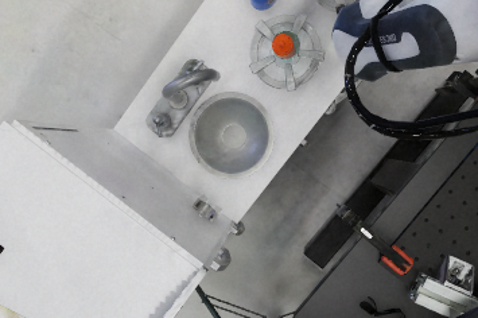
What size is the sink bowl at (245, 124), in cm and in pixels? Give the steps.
True size: about 16.3 cm
Opposite edges: (231, 91), (231, 178)
Size in pixels = 178 - 91 = 87 px
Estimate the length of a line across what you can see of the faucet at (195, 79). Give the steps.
True size: about 9.2 cm
Opposite edges: (165, 98), (214, 69)
Size in pixels = sqrt((214 - 165)^2 + (98 - 69)^2) = 57 px
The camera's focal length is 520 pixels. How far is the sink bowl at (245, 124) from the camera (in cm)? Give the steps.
Depth = focal length * true size / size in pixels = 520 * 16.3 / 87 = 97.4 cm
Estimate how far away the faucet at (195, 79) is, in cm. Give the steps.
Depth = focal length * true size / size in pixels = 520 * 9.2 / 57 = 83.9 cm
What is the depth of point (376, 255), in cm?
75.8
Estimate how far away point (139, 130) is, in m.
1.008
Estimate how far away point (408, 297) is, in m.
0.765
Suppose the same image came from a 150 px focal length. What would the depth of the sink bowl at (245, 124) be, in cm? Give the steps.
Depth = focal length * true size / size in pixels = 150 * 16.3 / 87 = 28.1 cm
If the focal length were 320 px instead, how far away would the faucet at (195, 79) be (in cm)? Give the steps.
Depth = focal length * true size / size in pixels = 320 * 9.2 / 57 = 51.6 cm
